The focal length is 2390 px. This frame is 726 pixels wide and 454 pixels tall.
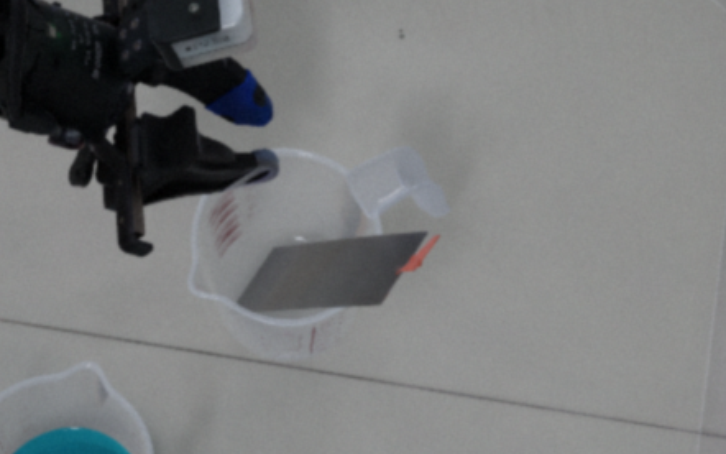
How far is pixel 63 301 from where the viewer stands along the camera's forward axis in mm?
1240

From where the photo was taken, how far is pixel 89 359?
4.030 ft

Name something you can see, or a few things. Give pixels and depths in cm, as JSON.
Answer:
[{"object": "metal plate", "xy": [306, 277], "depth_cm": 118.8}]

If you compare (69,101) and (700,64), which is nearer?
(69,101)

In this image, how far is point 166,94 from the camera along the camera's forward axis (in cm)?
128.5

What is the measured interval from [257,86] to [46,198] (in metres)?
0.155

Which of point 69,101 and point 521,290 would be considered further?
point 521,290

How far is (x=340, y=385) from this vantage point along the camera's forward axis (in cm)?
122.4

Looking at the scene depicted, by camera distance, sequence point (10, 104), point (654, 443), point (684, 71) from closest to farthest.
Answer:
point (10, 104) < point (654, 443) < point (684, 71)

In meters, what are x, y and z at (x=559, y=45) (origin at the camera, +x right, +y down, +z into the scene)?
(0.106, -0.098, 1.297)

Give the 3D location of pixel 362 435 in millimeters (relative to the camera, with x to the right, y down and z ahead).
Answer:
(0, 105, 1214)

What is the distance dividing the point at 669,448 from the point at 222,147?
0.281 metres

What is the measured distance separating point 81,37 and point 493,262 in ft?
0.909

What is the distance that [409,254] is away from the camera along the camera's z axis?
1118 mm

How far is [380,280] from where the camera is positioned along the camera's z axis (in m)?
1.122

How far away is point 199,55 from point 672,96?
1.065 ft

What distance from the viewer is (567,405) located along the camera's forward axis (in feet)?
4.003

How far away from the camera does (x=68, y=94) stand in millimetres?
1079
